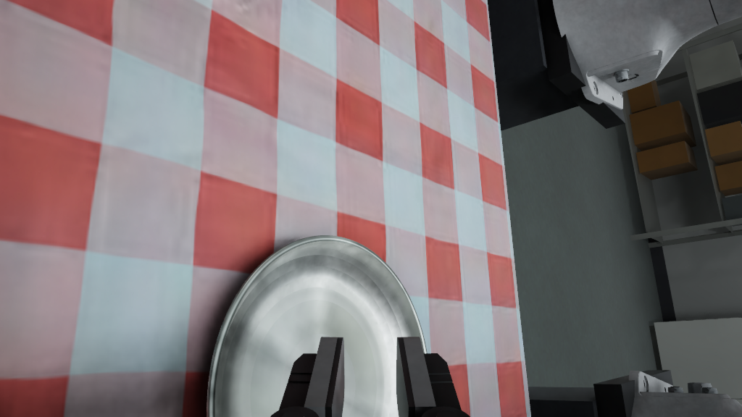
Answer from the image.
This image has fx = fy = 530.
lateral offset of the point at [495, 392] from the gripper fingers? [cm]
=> right 8.8
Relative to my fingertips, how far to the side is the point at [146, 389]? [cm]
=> left 7.9
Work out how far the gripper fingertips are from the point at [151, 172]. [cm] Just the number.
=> 11.7
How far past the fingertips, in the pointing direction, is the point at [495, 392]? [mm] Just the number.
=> 184
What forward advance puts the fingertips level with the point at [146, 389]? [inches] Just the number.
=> 1.0
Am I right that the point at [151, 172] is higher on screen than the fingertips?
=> yes
